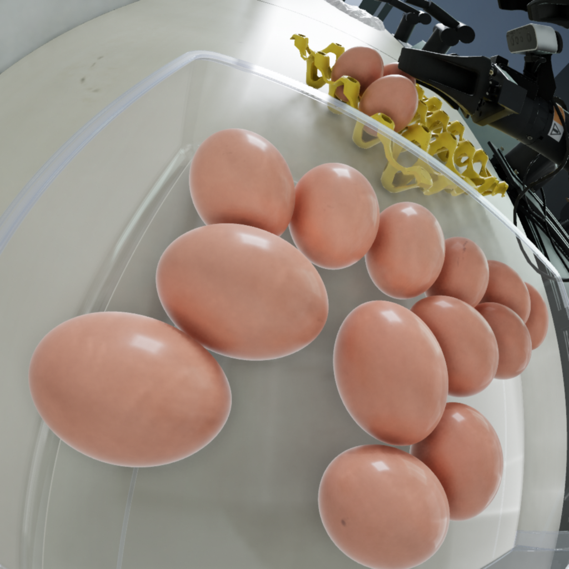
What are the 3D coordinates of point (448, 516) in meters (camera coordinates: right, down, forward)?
(0.054, 0.077, 0.061)

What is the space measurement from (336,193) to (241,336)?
67 mm

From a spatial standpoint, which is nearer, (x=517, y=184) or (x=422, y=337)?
(x=422, y=337)

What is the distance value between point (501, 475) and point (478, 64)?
0.845 ft

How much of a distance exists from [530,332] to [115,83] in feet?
1.210

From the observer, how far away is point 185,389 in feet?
0.188

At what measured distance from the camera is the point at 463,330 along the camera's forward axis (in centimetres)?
10.2

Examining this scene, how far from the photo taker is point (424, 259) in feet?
0.379

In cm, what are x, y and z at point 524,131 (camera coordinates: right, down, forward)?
(21.4, -13.6, 16.3)

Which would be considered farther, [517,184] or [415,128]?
[517,184]

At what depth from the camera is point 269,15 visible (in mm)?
359

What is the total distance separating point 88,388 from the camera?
0.046 meters

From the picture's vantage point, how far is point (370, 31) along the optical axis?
0.674m

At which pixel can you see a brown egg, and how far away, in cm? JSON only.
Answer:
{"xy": [248, 176], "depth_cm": 9.3}

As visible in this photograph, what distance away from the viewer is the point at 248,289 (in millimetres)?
72

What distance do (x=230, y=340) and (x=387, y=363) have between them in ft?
0.159

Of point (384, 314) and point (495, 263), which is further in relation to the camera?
point (495, 263)

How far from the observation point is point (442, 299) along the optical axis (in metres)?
0.115
